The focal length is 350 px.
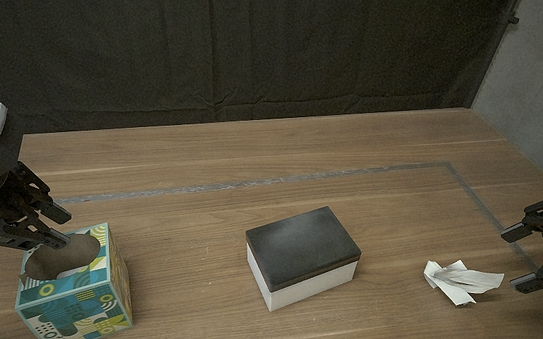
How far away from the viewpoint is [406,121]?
1.030 meters

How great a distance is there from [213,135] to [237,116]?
0.103 meters

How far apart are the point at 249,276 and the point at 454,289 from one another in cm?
34.4

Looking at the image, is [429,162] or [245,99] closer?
[429,162]

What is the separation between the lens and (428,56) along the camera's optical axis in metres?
0.972

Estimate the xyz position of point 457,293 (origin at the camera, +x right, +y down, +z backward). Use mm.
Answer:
(304, 203, -576)

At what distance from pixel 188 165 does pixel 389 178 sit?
19.08 inches

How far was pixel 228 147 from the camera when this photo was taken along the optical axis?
90.9 cm

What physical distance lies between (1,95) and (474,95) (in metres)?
1.299

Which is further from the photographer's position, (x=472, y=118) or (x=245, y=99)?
(x=472, y=118)

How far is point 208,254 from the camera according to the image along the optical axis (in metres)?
0.658

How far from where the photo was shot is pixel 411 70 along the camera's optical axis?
99.3 cm

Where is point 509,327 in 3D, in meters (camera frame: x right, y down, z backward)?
(0.385, 0.255, -0.568)

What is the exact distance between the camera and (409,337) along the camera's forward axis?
550 mm

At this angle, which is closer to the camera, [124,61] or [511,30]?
[124,61]

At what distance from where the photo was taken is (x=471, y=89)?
1.059 meters

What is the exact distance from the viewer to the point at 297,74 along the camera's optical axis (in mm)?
944
